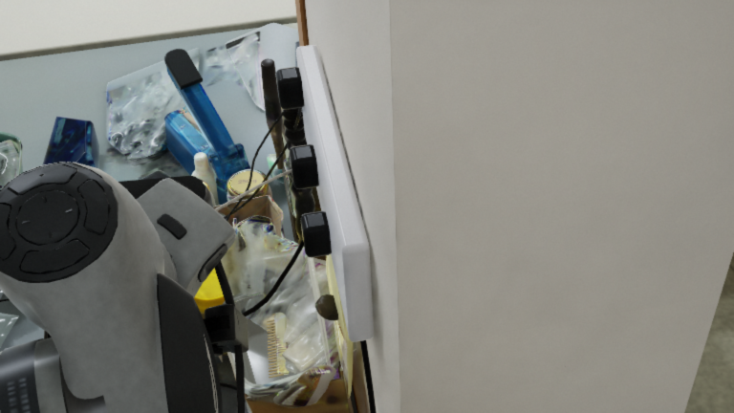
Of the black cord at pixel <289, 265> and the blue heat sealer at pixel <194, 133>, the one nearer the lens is the black cord.
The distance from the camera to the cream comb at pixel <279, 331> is 111.5 centimeters.
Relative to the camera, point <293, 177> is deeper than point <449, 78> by 38.5 centimeters.
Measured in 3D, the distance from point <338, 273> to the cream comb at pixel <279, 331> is 30.4 centimeters.
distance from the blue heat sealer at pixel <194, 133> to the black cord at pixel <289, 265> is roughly 70.1 centimeters
